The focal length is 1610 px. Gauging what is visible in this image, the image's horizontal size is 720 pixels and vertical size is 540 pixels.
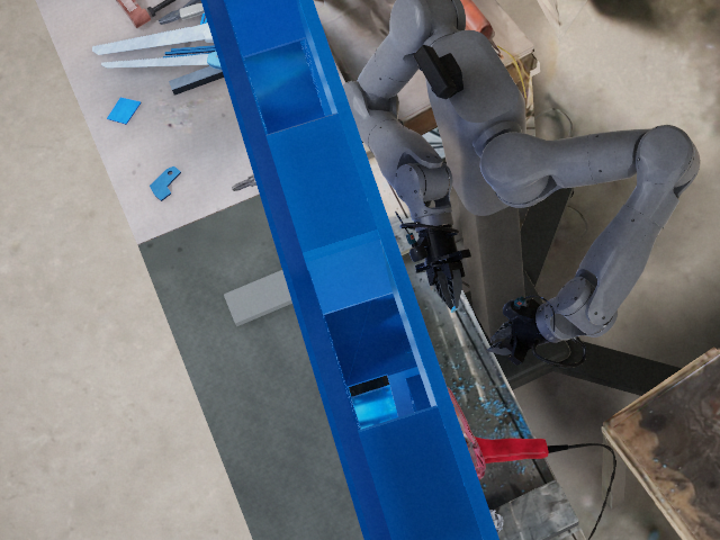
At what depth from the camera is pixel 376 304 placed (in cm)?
262.3

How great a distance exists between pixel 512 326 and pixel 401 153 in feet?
1.409

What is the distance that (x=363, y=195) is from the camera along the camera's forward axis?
7.169 ft

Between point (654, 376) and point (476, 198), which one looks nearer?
point (476, 198)

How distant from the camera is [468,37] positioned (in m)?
3.100

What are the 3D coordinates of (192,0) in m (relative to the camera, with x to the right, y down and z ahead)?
(-0.397, -0.640, 3.826)

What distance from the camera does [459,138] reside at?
3.085m

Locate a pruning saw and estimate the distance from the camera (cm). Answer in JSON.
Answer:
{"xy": [147, 42], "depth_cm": 378.5}

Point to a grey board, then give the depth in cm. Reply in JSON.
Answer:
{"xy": [252, 297], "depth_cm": 343.7}

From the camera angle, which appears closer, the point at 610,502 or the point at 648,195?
the point at 648,195

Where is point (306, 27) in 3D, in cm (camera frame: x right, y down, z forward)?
(-7.9, -36.0, 239.3)

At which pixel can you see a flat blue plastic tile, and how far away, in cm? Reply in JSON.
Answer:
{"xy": [124, 110], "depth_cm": 371.4}

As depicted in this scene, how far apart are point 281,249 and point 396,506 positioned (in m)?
0.398

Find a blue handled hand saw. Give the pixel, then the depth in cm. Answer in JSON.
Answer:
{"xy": [156, 62], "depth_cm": 372.7}

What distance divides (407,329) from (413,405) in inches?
18.83

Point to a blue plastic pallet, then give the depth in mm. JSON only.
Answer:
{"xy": [296, 122], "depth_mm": 2804}

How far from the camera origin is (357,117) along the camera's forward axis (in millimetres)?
3355

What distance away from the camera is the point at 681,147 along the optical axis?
112.82 inches

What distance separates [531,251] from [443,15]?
3.782 ft

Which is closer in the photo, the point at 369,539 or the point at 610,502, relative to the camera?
the point at 369,539

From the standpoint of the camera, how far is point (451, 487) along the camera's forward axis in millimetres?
1979

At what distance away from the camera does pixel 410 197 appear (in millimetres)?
3148
